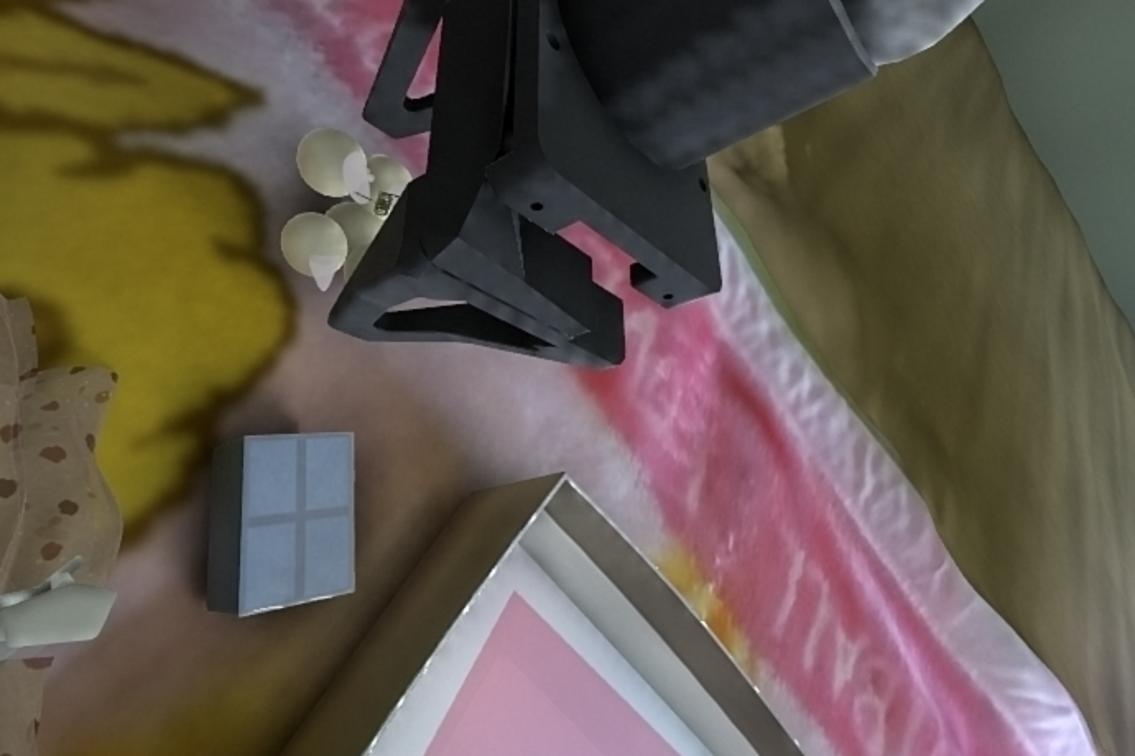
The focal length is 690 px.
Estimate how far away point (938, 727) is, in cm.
37.8
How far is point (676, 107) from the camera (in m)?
0.136
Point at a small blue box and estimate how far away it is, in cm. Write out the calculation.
Position in the image: (282, 521)
Edge pixels: (278, 433), (280, 607)
Size in the image = √((280 − 278)² + (607 − 433)²) = 174 px
Physical size ≈ 4.0 cm
Distance from the camera = focal length × physical size ÷ size in the image = 690 × 4.0 ÷ 174 = 15.9 cm
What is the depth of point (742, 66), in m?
0.127
